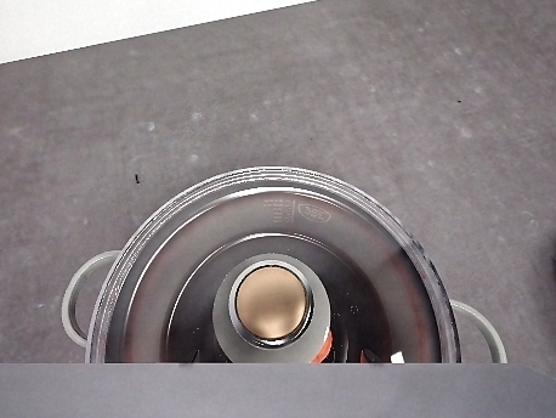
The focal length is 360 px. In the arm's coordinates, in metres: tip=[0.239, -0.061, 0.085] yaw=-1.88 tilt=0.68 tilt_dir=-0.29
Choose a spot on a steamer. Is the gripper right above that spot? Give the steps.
Steamer: at (71, 312)
Going straight down, the gripper lands at: (279, 366)
Error right in the image: about -0.148 m
Error up in the image: about 0.035 m
Image right, in the arm's axes = (cos(yaw), sin(yaw)) = (cos(-1.88), sin(-1.88)) = (-0.304, -0.953)
Image up, in the arm's axes = (-sin(yaw), cos(yaw)) = (0.953, -0.304)
Move = error right * image right + error up * image up = -0.148 * (-0.304, -0.953) + 0.035 * (0.953, -0.304) = (0.078, 0.130) m
Goal = tip + move = (0.239, -0.061) + (0.078, 0.130) = (0.317, 0.069) m
Length of the move = sqrt(0.078^2 + 0.130^2) = 0.152 m
Lined up (within 0.02 m)? 0.152 >= 0.02, so no
